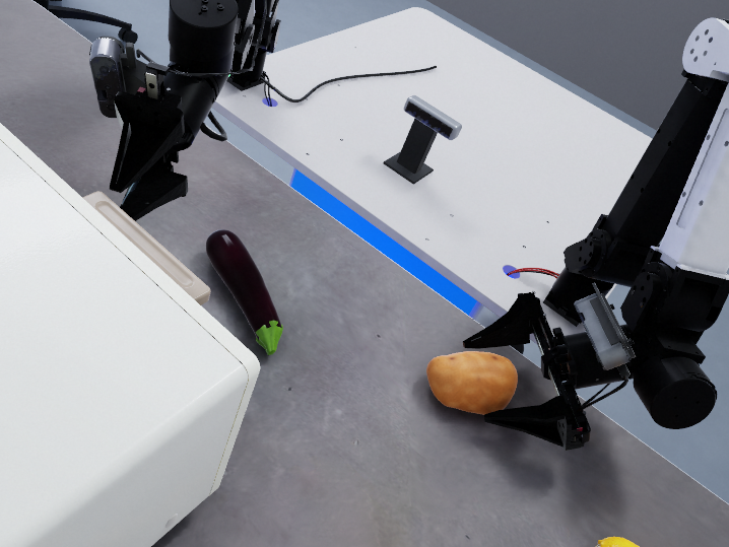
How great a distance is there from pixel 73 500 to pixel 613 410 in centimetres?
178.0

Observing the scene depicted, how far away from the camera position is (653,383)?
2.310 feet

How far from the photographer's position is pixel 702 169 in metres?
0.700

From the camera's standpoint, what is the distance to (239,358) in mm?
477

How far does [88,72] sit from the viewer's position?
1004mm

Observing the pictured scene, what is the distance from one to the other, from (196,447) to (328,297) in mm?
373

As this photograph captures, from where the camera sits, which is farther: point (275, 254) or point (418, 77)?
point (418, 77)

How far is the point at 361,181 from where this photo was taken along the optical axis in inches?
39.90

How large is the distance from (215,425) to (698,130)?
1.881ft

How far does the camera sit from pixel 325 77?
1197mm

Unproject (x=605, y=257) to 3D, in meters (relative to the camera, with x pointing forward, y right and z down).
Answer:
(0.832, 0.279, -0.021)

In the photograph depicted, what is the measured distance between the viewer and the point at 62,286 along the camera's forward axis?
47.2 cm

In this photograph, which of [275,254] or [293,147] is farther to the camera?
[293,147]

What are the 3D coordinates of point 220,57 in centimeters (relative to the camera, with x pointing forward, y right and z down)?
(63.6, -13.5, -20.4)

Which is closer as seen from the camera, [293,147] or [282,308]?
[282,308]

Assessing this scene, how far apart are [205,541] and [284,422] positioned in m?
0.139

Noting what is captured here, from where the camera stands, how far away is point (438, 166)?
3.619 ft
